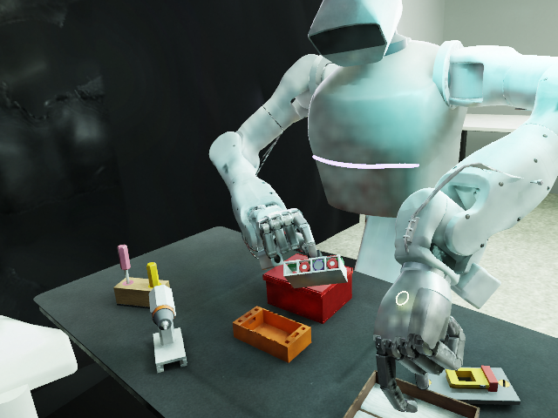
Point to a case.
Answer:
(258, 326)

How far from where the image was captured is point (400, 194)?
0.95 metres

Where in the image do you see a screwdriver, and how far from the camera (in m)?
[151, 268], 0.967 m

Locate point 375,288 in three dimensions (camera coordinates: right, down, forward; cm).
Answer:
(23.0, 19.0, 101.7)

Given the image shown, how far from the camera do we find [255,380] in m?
0.74

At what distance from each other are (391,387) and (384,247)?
677mm

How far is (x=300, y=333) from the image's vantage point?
0.81m

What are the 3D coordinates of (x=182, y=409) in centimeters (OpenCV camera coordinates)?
(-15.6, 32.5, 68.9)

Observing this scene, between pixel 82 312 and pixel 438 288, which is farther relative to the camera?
pixel 82 312

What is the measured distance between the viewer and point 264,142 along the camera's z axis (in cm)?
117.2

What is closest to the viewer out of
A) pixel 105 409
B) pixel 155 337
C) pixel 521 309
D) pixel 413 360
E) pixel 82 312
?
pixel 413 360

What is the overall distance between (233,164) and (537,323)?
1810 millimetres

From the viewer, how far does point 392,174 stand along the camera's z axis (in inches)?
36.60

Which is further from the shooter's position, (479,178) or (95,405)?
(95,405)

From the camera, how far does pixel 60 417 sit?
65.58 inches

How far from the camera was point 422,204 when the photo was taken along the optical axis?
531 millimetres

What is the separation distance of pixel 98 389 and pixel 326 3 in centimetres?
173.7

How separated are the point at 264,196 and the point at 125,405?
1.23m

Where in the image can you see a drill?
(172,351)

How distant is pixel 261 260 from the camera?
35.58 inches
